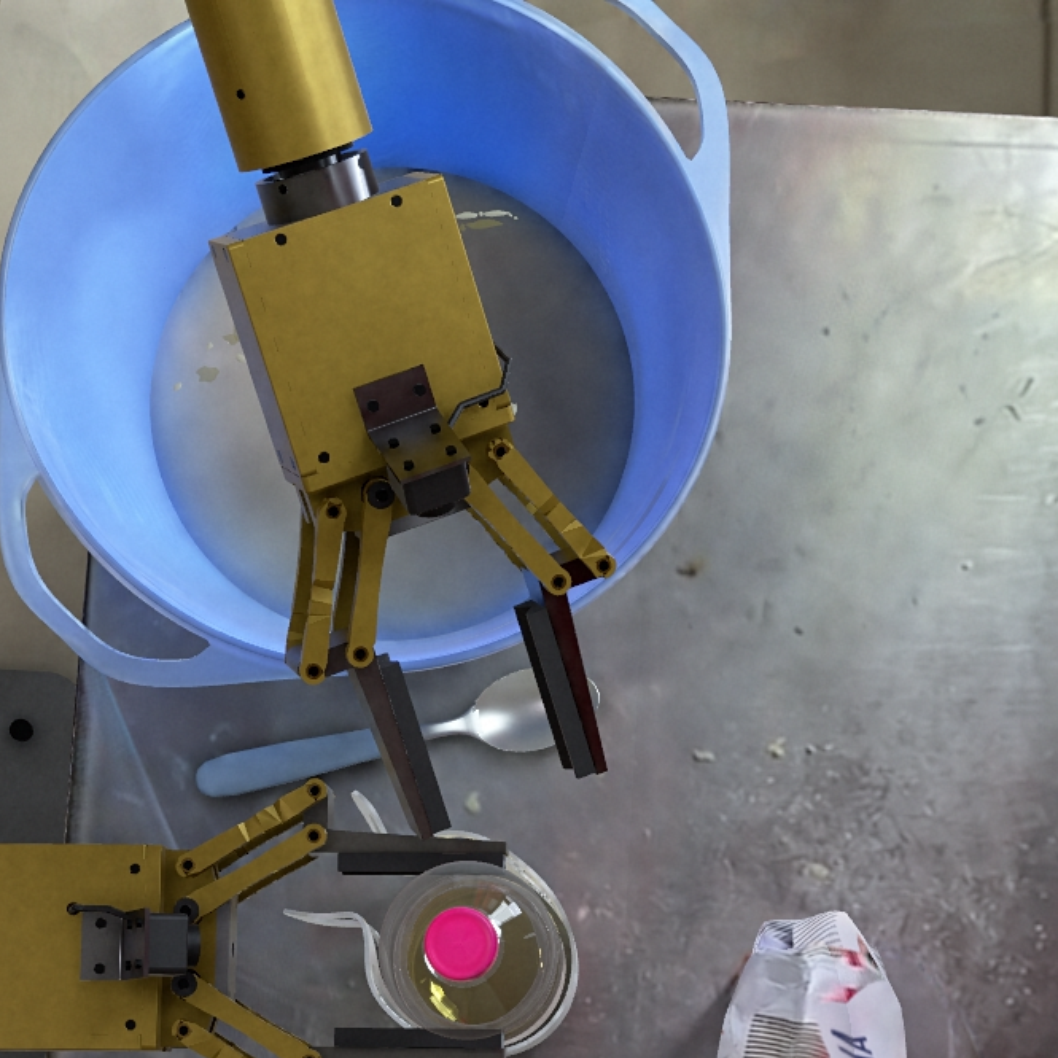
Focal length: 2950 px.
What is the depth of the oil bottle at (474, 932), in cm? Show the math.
Actual span ≈ 7.0 cm
Opposite edges: (462, 1038), (483, 862)
Span in pixels = √((483 − 462)² + (1038 − 862)²) = 177 px
Distance from the camera = focal length × actual span ÷ span in pixels = 2950 × 7.0 ÷ 177 = 116.7 cm
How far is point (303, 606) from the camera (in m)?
1.096
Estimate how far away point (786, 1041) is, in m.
1.253
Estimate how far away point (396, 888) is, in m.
1.391
